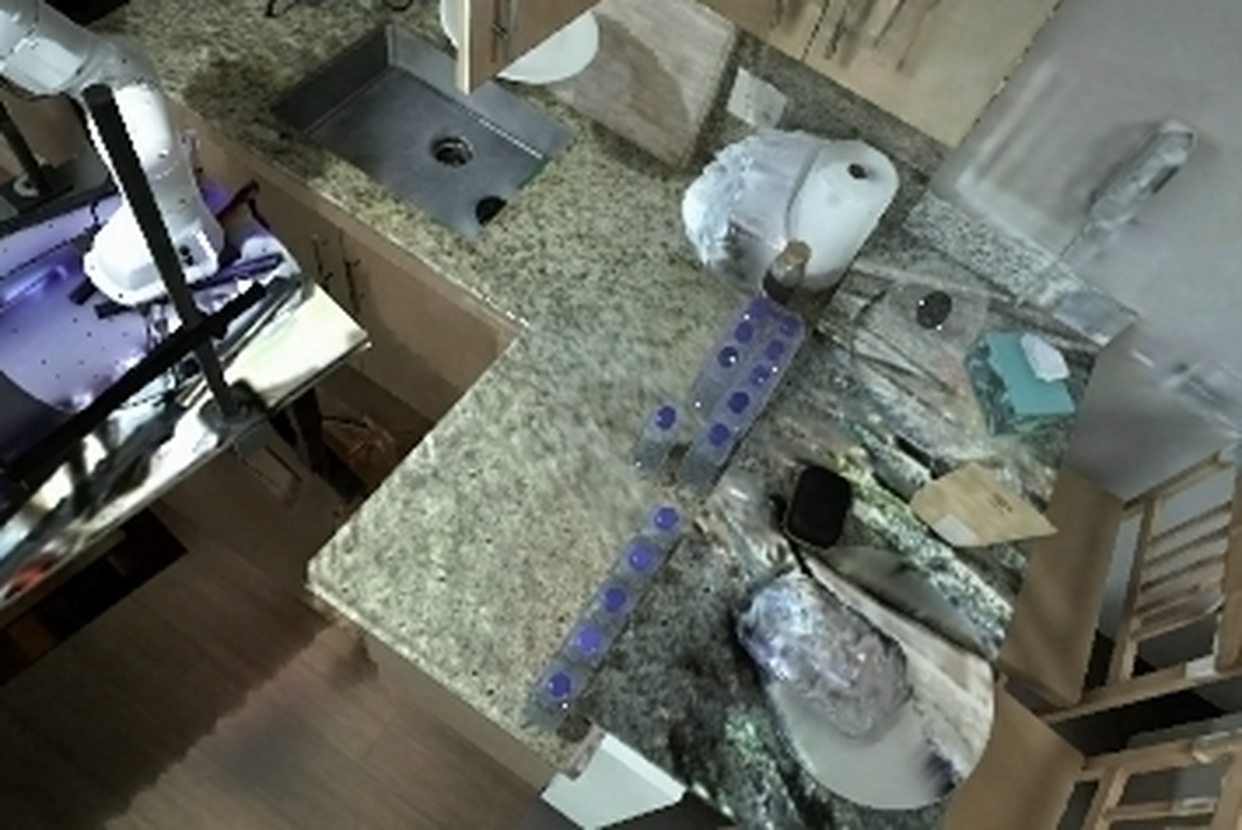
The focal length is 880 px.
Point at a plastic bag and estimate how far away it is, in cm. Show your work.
Location: (851, 691)
Opposite edges: (754, 592), (895, 709)
Span in pixels = √((895 - 754)² + (709 - 592)²) = 183 px
Real span ≈ 25.9 cm
Distance from the camera = focal length × real span / span in pixels = 880 × 25.9 / 183 = 124.5 cm
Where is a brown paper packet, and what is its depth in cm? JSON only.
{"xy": [960, 509], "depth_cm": 140.5}
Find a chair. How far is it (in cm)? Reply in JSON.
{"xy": [1033, 642], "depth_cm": 179.1}
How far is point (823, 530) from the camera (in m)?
1.379
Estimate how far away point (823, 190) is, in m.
1.637
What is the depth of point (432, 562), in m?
1.398
